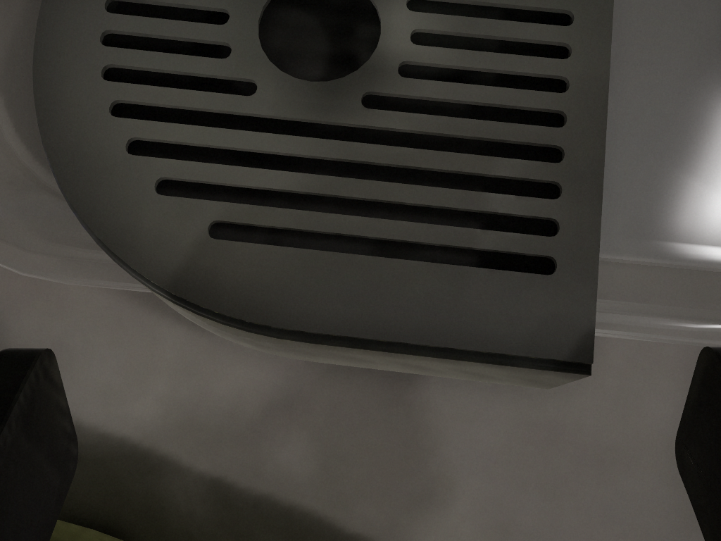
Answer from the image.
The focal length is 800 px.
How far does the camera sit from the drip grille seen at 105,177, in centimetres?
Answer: 13.0cm
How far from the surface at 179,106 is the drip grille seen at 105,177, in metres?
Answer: 0.017m
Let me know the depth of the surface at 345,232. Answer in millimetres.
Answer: 128mm
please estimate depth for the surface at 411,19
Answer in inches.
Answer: 5.4in
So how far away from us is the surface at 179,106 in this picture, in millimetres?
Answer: 133mm
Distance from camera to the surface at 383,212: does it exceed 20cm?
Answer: No
